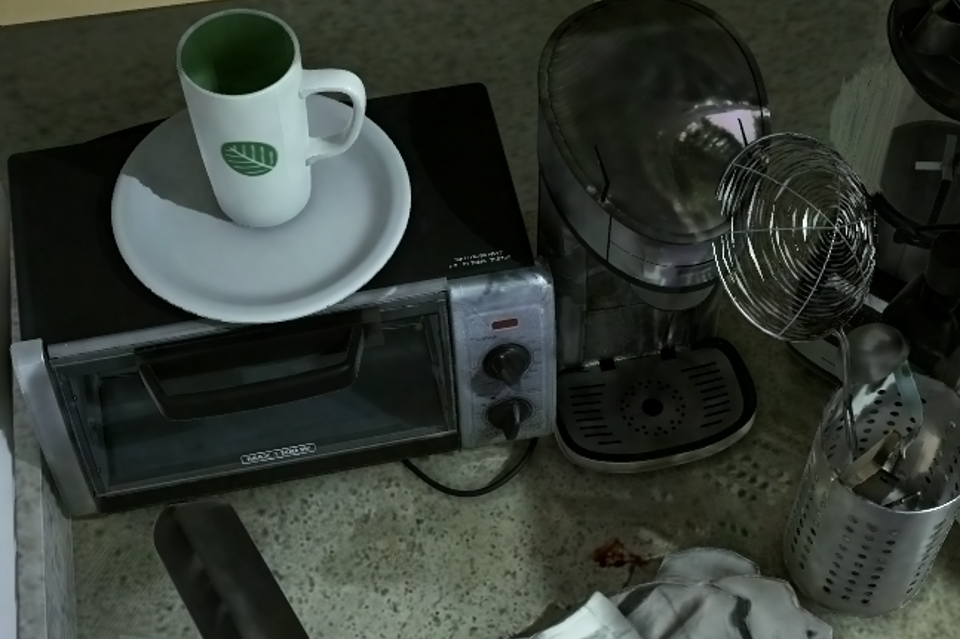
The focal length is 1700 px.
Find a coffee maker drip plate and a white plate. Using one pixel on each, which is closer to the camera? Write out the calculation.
Coffee maker drip plate: pixel (610, 401), depth ≈ 142.4 cm
White plate: pixel (169, 223), depth ≈ 126.4 cm
Compare the depths: 126.4 < 142.4
Closer: white plate
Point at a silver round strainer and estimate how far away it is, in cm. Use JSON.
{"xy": [873, 217], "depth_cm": 120.3}
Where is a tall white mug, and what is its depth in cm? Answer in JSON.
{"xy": [252, 88], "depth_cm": 123.8}
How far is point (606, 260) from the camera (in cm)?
120.6
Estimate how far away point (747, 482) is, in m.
1.41
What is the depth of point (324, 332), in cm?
123.1
